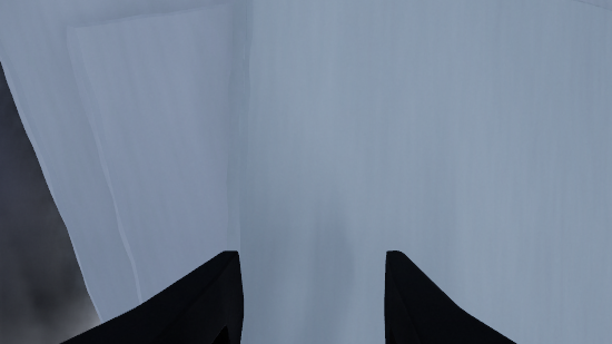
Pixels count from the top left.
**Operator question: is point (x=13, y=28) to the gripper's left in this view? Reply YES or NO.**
YES

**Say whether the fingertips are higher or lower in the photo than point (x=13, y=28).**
lower

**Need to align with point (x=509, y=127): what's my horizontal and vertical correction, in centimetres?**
right by 4.6 centimeters, then up by 1.1 centimeters

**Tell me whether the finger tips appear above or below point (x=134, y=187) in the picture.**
below

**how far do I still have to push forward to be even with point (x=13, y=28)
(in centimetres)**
3.1 centimeters

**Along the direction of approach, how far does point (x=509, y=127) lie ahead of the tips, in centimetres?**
4.7 centimeters

